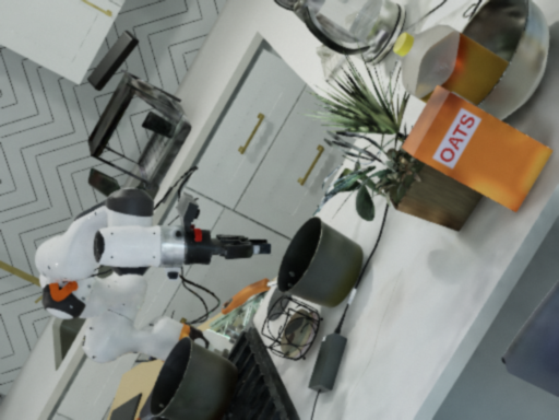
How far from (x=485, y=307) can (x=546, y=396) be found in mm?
374

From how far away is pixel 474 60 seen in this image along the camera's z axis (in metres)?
2.305

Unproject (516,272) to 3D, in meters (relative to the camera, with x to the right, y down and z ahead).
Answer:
(0.388, 0.103, 2.164)

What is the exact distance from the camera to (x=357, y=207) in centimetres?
241.1

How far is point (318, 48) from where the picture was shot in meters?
3.429

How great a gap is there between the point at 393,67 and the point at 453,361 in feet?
3.344

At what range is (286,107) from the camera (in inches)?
172.86

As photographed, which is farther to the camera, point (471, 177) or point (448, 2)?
point (448, 2)

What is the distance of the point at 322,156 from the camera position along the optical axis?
14.668 ft

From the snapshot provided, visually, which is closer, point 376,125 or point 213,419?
point 376,125

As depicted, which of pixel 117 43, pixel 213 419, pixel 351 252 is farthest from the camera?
pixel 117 43

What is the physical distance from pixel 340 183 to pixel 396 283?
0.734 ft

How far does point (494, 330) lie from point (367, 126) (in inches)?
17.52

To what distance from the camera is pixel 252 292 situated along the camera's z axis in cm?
278.5

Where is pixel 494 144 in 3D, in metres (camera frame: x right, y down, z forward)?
(0.351, -0.106, 2.168)

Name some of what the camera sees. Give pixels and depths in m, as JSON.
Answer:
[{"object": "cast iron grate", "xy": [269, 387], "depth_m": 2.765}, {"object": "potted green plant", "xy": [421, 184], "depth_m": 2.303}, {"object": "black power adapter", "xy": [331, 365], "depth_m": 2.550}, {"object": "orange carton", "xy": [461, 152], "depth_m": 2.159}, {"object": "dark pot", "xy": [319, 249], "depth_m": 2.628}]

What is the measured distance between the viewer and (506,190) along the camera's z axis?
2.195 metres

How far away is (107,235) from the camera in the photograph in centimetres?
268.2
